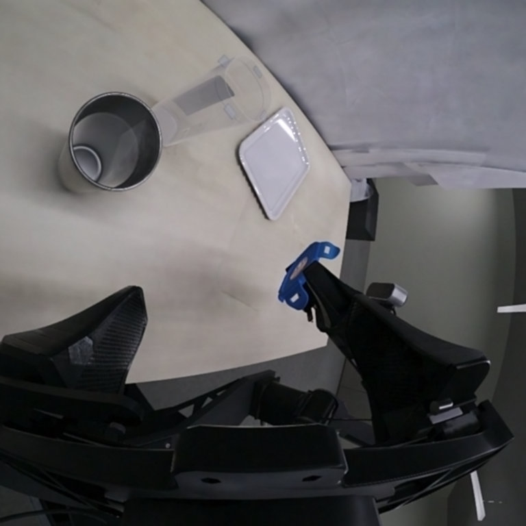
Operator: Along the gripper's axis, how far is the clear container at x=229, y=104 ahead of the jaws?
A) 28.0 in
B) 6.5 in
C) 10.6 in
D) 17.2 in
Robot: B) 6.5 in
Operator: Along the gripper's axis, how far is the blue lid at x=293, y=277 ahead of the jaws?
A) 26.4 in
B) 4.2 in
C) 14.3 in
D) 7.7 in
Robot: D) 7.7 in
Operator: Along the gripper's axis, how far is the metal cup at x=103, y=151 ahead of the jaws?
A) 3.3 in
B) 7.8 in
C) 5.1 in
Robot: C) 5.1 in
Operator: Along the gripper's axis, how far is point x=312, y=287 ahead of the jaws?
A) 1.6 in
B) 3.8 in
C) 5.8 in
D) 2.5 in
Robot: C) 5.8 in
